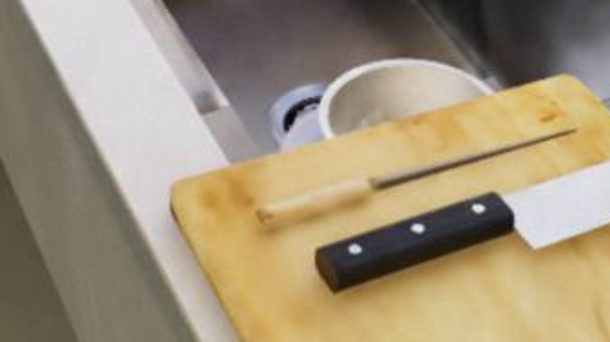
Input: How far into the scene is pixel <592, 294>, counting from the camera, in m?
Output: Maybe 0.744 m.
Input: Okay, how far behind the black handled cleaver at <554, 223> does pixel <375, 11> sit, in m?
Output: Pixel <375, 11> sits 0.583 m further back.
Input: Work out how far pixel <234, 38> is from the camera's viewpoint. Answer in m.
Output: About 1.312 m.
